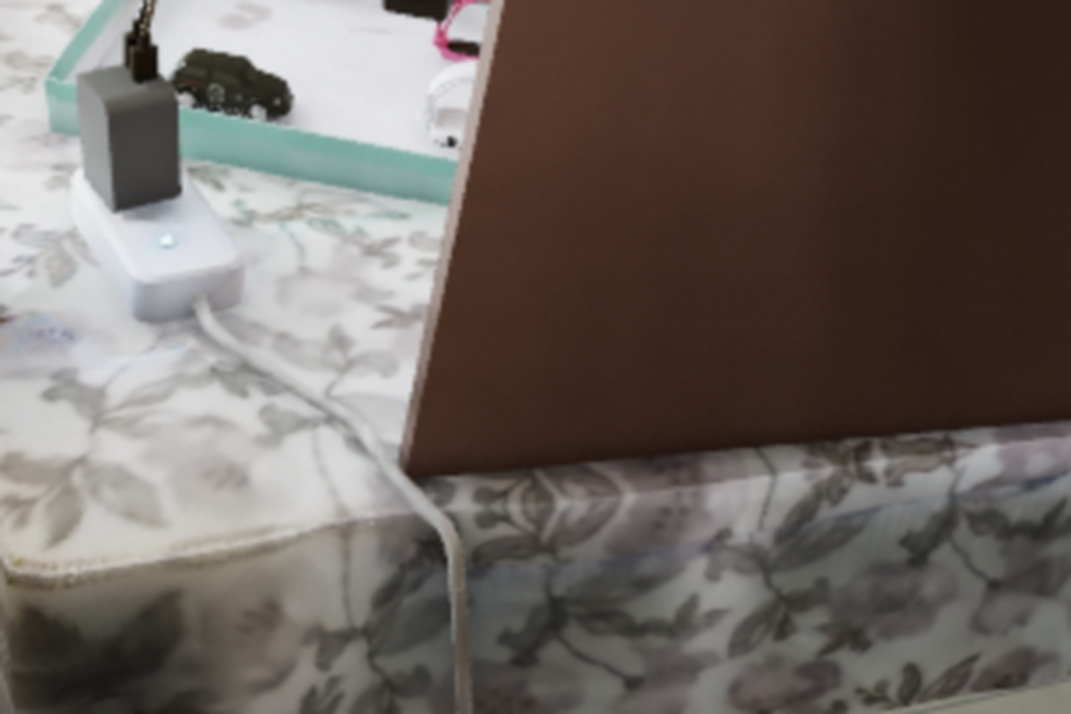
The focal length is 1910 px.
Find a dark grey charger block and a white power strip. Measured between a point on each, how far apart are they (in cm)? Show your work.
Dark grey charger block: at (134, 176), depth ~ 100.6 cm
White power strip: at (152, 285), depth ~ 98.1 cm
Offset across the image ~ 6.3 cm
Depth offset = 100.6 - 98.1 = 2.5 cm
Total distance = sqrt(offset across the image**2 + depth offset**2) = sqrt(6.3**2 + 2.5**2) = 6.8 cm
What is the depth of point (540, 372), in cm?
89.2
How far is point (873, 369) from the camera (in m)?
0.95
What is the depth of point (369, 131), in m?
1.17
